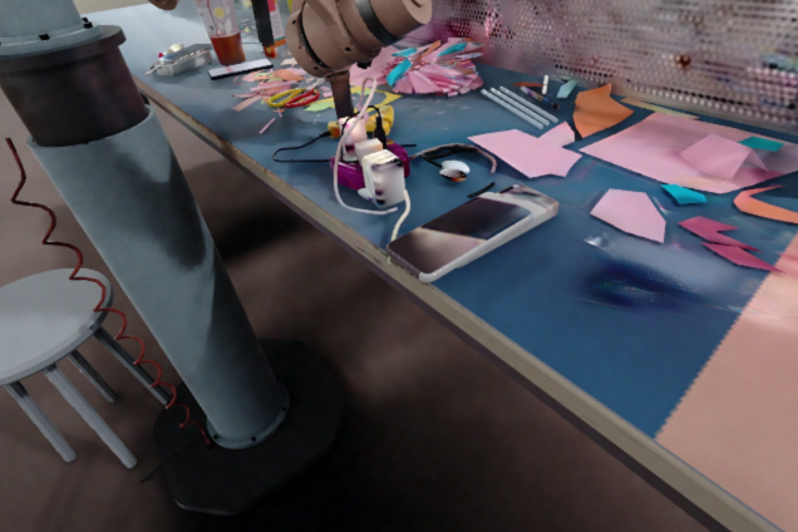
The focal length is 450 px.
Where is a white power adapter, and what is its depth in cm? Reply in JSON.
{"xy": [385, 195], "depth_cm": 56.6}
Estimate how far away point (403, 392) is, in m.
1.23
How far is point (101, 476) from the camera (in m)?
1.11
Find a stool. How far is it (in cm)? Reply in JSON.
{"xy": [40, 306], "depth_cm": 95.7}
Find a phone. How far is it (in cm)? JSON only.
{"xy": [418, 251], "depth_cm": 45.8}
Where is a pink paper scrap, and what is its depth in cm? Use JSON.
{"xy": [626, 213], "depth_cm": 52.3}
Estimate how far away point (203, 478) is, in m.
1.04
